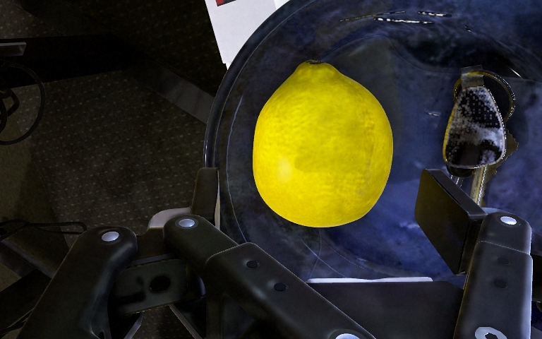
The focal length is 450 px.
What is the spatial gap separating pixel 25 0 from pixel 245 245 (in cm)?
123.6

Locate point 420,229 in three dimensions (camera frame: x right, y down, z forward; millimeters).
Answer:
(81, 33, 245)

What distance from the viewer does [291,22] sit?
0.631 ft

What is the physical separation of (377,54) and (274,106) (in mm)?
67

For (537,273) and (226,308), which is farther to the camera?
(537,273)

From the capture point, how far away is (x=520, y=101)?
20.8 cm

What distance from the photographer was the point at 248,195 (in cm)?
23.5

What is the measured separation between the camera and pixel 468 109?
20.9 centimetres

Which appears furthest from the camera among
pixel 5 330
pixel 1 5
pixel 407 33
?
pixel 1 5

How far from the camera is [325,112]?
0.598ft

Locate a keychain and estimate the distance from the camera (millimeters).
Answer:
(473, 124), 208 millimeters

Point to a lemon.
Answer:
[323,141]

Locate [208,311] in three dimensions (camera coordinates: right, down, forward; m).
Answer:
(-0.014, 0.033, 0.104)

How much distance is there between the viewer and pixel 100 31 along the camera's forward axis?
106.0 cm

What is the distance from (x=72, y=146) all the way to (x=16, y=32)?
0.33m

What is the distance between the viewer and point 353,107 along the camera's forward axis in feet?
0.61

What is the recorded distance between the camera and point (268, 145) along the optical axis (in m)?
0.19

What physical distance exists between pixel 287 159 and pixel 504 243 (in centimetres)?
9.1

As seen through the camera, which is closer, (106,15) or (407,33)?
(407,33)
